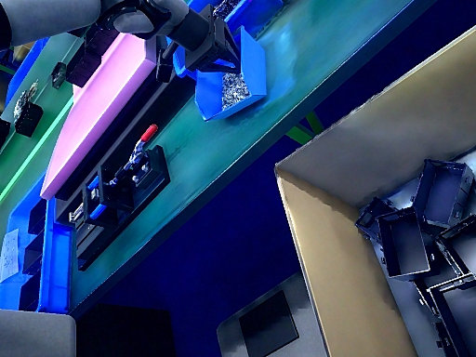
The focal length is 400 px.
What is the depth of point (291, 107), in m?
0.637
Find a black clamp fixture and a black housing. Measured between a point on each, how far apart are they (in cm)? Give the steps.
Black clamp fixture: pixel (96, 219), depth ≈ 84.4 cm
Black housing: pixel (412, 251), depth ≈ 78.7 cm
Offset in the image plane ≈ 64.5 cm
Depth offset = 84.4 - 78.7 = 5.7 cm
Straight-line distance = √(offset in the image plane² + depth offset²) = √(64.5² + 5.7²) = 64.8 cm
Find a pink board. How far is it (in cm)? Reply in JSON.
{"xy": [137, 66], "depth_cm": 79.7}
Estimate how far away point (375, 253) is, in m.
0.895
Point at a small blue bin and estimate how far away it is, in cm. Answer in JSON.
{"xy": [255, 76], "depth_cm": 67.4}
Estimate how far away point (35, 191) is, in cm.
120.0
